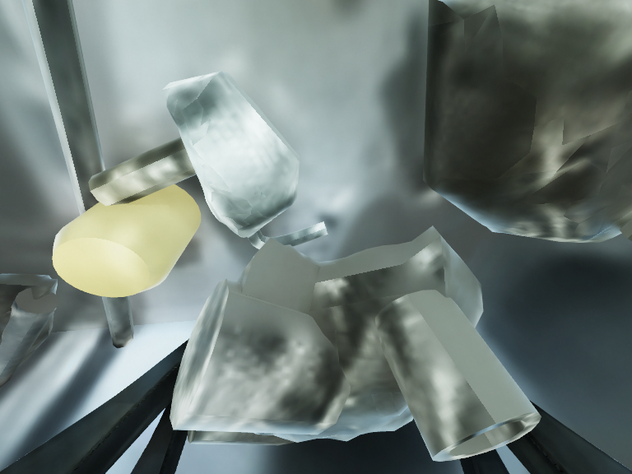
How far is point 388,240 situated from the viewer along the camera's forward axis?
0.373ft

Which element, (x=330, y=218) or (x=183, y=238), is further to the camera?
(x=330, y=218)

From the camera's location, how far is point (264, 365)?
1.97 inches

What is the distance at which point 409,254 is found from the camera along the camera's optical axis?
0.068m

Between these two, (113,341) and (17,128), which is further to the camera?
(113,341)

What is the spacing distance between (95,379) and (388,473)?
12.4 cm

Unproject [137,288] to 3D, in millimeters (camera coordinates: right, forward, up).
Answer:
(-52, 68, -15)

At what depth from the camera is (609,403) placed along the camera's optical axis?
8.1 cm

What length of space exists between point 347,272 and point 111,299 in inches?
3.64

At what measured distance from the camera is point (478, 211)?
0.066m

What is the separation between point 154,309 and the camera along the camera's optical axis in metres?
0.115

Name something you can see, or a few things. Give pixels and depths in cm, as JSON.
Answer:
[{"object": "yellow cap", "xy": [127, 254], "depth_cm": 6.2}]

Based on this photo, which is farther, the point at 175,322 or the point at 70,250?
the point at 175,322

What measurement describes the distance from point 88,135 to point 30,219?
0.159 feet

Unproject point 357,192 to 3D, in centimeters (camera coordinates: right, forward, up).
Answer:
(1.7, 9.5, 1.8)

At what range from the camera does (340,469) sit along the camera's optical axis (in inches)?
3.44

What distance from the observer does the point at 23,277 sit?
0.080 m

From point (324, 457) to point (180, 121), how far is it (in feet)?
0.390
